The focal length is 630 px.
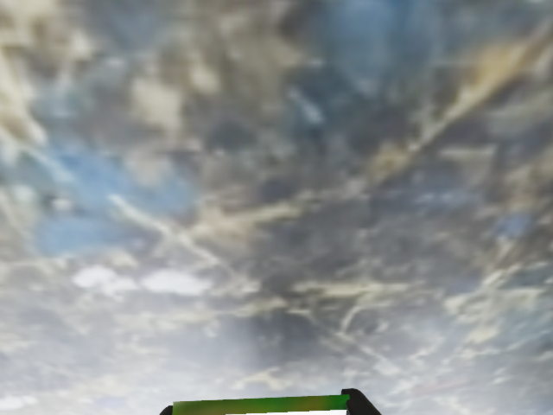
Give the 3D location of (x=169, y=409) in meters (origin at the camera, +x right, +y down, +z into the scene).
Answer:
(-0.018, 0.034, 0.106)

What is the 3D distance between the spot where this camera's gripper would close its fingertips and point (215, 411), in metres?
0.01

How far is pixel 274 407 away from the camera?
0.10 m

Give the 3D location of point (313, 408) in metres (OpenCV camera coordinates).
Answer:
(0.006, 0.032, 0.101)

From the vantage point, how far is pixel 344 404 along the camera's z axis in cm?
10.1

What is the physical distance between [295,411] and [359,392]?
1.2cm

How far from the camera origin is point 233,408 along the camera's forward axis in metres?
0.10

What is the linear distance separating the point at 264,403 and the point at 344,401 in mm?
13

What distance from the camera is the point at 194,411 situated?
101mm

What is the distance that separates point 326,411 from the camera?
0.331 ft

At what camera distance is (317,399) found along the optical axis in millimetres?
102

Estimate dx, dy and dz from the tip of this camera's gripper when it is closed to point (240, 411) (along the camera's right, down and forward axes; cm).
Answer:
(-0.3, -0.6, -1.1)

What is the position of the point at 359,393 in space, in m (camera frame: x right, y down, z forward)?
(0.014, 0.031, 0.105)

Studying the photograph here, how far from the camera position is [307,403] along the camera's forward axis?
10.2 centimetres

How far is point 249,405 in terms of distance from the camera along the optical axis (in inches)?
3.99

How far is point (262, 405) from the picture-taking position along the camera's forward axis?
0.10 m
